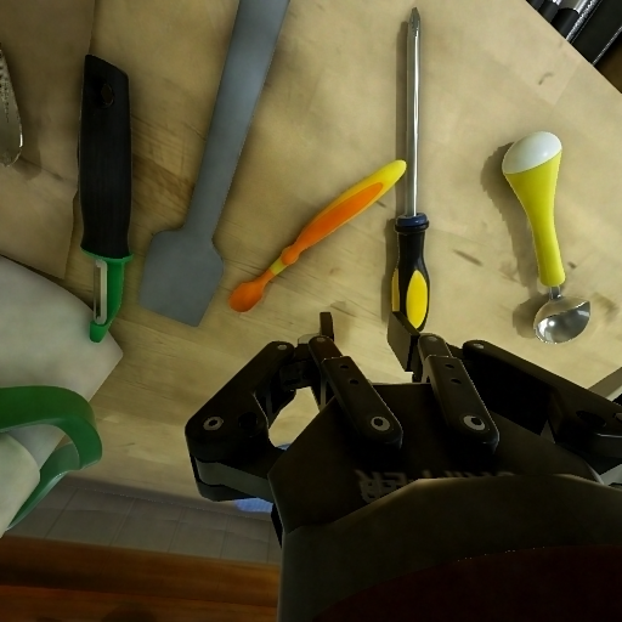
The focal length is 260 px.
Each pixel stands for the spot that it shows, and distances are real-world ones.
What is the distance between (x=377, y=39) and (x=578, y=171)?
161 millimetres

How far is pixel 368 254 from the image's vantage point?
8.07 inches

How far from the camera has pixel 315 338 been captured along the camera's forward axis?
12.3cm

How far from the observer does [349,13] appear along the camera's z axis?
135mm

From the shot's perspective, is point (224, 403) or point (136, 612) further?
point (136, 612)

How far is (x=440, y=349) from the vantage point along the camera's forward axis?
4.44 inches

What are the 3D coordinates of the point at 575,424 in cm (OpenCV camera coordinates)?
(7.6, 3.3, 7.4)

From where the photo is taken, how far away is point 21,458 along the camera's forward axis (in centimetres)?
13.2

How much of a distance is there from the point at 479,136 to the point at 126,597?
54.5 centimetres

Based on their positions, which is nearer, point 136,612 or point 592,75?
point 592,75

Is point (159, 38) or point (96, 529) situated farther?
point (96, 529)

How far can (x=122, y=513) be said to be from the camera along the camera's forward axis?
0.39m

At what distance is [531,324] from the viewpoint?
245 mm

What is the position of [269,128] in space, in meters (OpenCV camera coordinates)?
(-0.026, -0.114, 0.160)

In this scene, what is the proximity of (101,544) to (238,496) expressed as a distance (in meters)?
0.48

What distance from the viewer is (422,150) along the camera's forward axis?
0.551 feet

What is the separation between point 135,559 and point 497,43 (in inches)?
25.61
